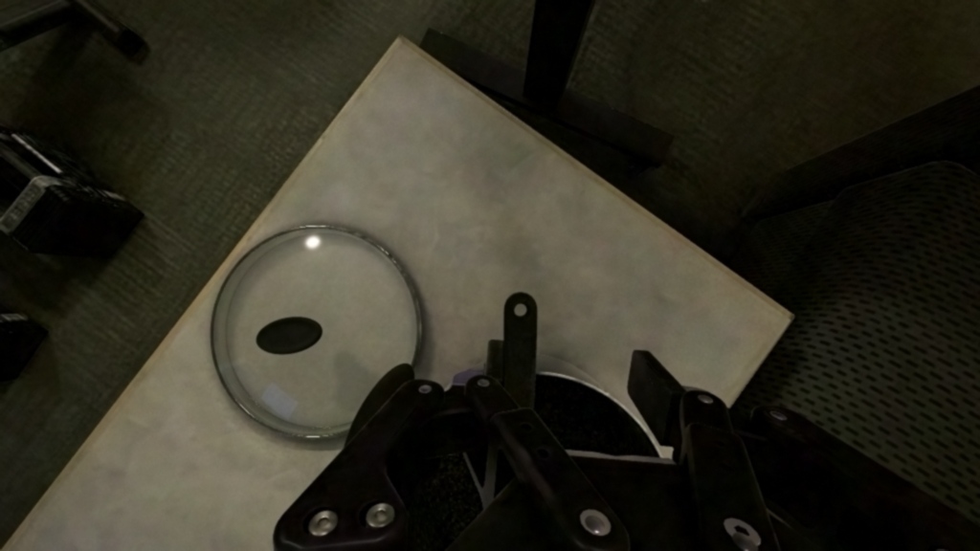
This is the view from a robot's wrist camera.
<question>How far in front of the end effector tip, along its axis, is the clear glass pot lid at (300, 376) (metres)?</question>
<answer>0.170 m.</answer>
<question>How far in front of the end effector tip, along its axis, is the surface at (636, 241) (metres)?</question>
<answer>0.250 m.</answer>
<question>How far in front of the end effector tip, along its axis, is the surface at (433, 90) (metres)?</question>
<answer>0.294 m.</answer>
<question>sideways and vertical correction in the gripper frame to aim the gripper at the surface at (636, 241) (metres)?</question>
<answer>Right: 0.120 m / up: 0.025 m.</answer>
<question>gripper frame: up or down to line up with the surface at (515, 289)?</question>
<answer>Down.</answer>
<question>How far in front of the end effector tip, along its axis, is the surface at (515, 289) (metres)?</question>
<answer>0.233 m.</answer>
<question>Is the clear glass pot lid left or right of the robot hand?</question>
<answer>Left.</answer>
